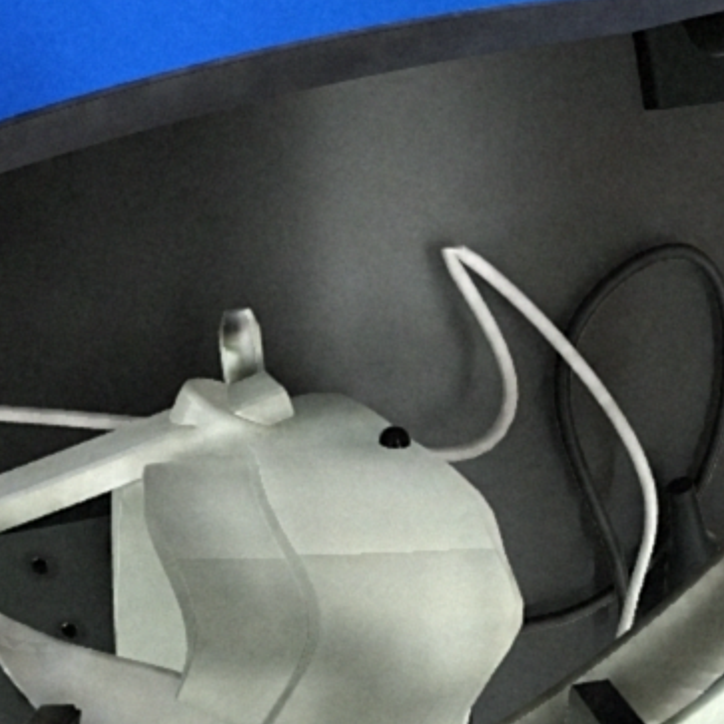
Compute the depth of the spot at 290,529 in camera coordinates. 10 cm
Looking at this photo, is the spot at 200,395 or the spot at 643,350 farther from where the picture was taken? The spot at 643,350
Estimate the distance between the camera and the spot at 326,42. 9 cm
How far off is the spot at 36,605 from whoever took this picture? 18 cm
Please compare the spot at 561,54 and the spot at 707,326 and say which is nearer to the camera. The spot at 561,54
